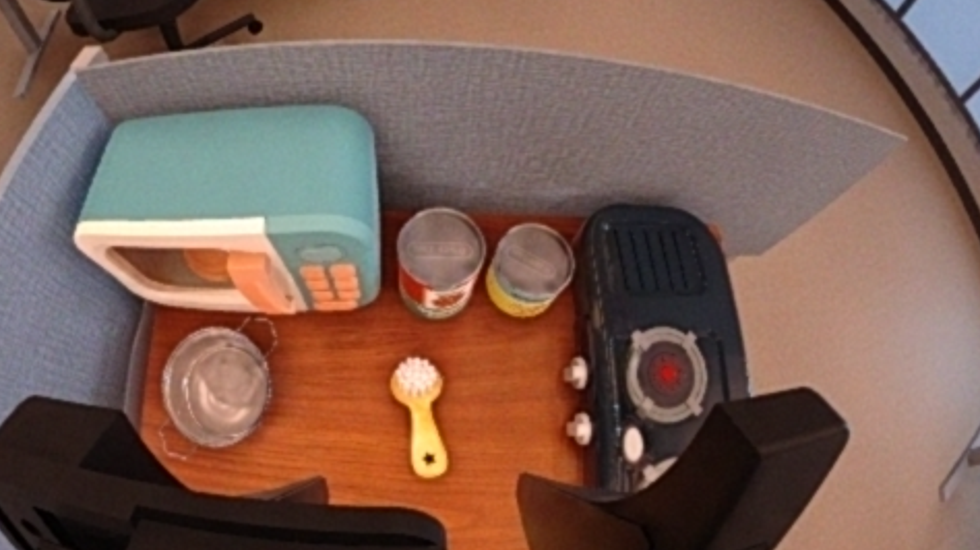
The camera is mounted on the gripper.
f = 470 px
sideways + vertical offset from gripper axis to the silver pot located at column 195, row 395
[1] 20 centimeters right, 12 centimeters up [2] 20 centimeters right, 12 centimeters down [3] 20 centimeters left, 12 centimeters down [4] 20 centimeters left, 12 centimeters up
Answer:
[3] 20 centimeters left, 12 centimeters down
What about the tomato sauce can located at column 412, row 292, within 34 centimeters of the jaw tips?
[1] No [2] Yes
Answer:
[2] Yes
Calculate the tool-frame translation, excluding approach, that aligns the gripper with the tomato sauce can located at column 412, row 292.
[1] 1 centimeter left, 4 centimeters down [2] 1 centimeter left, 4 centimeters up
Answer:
[1] 1 centimeter left, 4 centimeters down
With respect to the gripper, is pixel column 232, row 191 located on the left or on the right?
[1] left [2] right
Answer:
[1] left
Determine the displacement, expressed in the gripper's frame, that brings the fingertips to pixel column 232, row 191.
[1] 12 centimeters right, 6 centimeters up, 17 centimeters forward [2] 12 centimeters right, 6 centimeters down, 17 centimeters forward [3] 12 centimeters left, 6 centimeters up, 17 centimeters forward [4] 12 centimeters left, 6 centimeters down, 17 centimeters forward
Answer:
[3] 12 centimeters left, 6 centimeters up, 17 centimeters forward
